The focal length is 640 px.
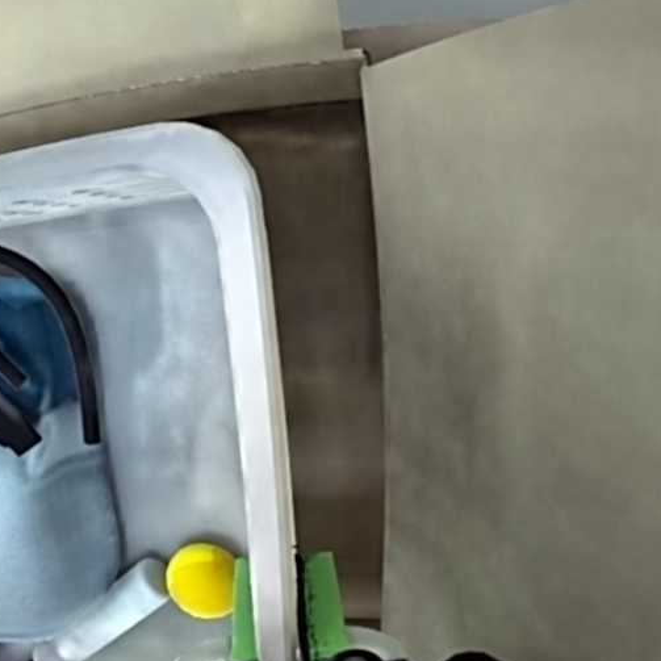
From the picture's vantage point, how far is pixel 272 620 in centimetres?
10.5

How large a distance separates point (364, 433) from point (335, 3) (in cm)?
17.9

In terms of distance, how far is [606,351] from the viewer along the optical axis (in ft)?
0.31

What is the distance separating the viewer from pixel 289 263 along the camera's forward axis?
0.26 meters

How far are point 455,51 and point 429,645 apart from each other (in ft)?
0.48

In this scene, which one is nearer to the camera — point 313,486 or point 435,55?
point 435,55

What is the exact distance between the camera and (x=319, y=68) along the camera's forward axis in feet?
0.53

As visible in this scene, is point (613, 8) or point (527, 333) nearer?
point (613, 8)

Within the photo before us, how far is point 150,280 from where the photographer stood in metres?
0.17

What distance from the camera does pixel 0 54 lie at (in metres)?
0.15

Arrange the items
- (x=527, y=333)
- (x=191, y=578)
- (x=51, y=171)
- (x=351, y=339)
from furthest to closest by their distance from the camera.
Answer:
(x=351, y=339) → (x=191, y=578) → (x=527, y=333) → (x=51, y=171)

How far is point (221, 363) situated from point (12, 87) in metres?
0.10

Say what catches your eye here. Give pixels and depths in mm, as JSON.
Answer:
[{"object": "small yellow ovoid", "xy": [210, 573], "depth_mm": 173}]

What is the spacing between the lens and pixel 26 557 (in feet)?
0.49

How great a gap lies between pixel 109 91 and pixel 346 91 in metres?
0.09

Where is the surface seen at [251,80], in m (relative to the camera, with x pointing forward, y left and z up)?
(0.170, 0.020, 0.071)

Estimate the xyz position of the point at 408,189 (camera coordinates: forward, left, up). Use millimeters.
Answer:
(144, -18, 32)

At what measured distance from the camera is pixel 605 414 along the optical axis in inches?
3.76
